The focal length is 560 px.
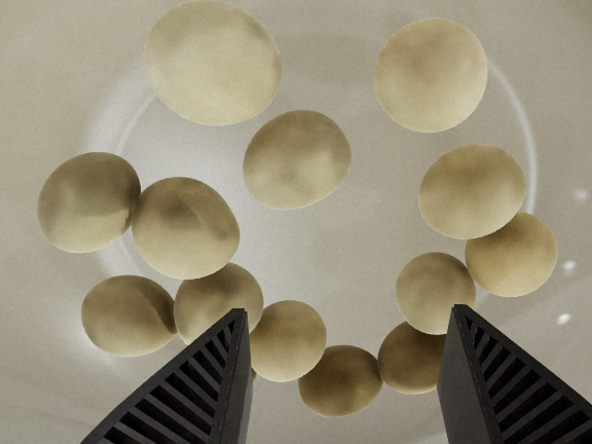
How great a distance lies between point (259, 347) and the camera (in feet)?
0.643

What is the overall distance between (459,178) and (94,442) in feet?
0.371

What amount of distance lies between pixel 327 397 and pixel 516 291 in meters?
0.081

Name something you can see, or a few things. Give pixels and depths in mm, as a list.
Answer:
- beige dough ball (422, 282): 184 mm
- raw dough ball (287, 142): 149 mm

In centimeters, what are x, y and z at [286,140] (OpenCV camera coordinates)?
(-0.3, -2.2, 15.0)

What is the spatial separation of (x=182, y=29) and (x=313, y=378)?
5.45 inches

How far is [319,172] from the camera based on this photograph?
5.83 inches

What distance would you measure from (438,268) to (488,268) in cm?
1.6

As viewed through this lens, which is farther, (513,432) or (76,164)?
(76,164)

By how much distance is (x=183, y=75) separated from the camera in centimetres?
13.4

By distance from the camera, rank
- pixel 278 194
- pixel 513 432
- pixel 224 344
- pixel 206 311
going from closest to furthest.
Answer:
pixel 513 432 → pixel 224 344 → pixel 278 194 → pixel 206 311

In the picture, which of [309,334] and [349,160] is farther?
[309,334]

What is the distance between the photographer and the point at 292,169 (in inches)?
5.80

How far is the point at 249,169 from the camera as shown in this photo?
0.155 metres

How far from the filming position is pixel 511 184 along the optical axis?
157mm

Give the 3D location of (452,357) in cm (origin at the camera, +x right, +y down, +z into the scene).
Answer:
(3.3, 2.8, 11.6)

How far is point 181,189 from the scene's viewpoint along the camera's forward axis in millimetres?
165

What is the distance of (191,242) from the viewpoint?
0.162 m
